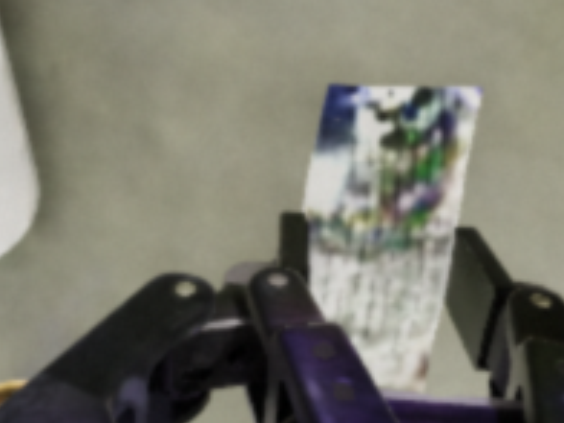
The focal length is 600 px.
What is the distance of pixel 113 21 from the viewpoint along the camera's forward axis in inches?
8.22

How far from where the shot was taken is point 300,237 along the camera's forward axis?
149mm

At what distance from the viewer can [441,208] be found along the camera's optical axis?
0.160 meters

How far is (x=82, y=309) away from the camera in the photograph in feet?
0.748

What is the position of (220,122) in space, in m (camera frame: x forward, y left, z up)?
(0.217, 0.022, 0.033)

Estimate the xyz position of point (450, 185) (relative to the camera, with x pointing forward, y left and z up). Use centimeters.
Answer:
(16.0, -4.5, 0.7)

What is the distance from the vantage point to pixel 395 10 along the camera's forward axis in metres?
0.213

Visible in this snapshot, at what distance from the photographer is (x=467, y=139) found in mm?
161

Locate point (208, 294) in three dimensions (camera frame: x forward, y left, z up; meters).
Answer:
(0.117, 0.014, -0.016)

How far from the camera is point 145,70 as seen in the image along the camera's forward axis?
213 millimetres

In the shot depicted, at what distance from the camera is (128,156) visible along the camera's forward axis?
0.716 feet

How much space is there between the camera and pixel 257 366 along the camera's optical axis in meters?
0.124
